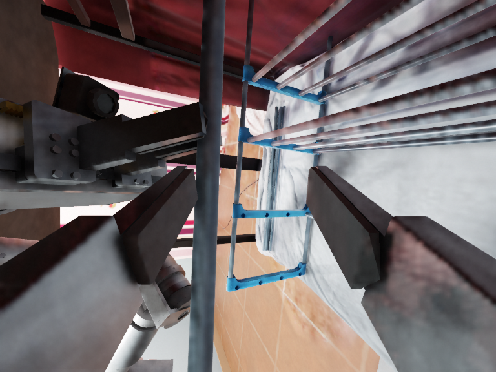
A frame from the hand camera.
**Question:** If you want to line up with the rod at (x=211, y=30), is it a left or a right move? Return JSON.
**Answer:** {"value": "left"}

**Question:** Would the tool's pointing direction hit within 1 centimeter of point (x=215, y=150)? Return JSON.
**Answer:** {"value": false}

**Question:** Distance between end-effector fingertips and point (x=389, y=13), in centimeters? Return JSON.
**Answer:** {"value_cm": 33.0}

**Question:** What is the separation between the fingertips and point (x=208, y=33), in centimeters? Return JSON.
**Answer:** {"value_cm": 8.5}

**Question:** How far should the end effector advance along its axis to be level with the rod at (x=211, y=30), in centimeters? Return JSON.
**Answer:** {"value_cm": 5.2}

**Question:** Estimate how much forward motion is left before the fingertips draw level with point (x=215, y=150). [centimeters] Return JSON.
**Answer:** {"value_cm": 2.5}

